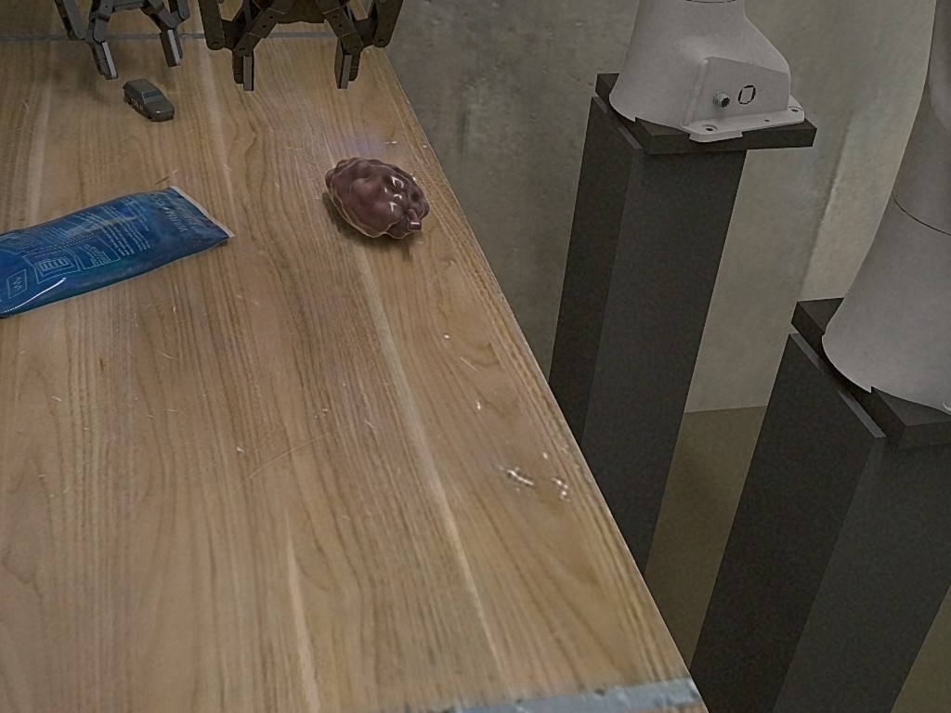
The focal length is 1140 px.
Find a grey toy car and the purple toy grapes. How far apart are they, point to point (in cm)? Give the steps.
Grey toy car: at (147, 103), depth ≈ 120.5 cm
Purple toy grapes: at (374, 205), depth ≈ 100.3 cm
Gap in the image plane ≈ 29.1 cm
Depth gap = 120.5 - 100.3 = 20.2 cm
Straight-line distance = √(gap in the image plane² + depth gap²) = √(29.1² + 20.2²) = 35.4 cm
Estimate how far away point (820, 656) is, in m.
1.031
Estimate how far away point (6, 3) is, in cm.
144.6
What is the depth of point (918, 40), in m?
1.922
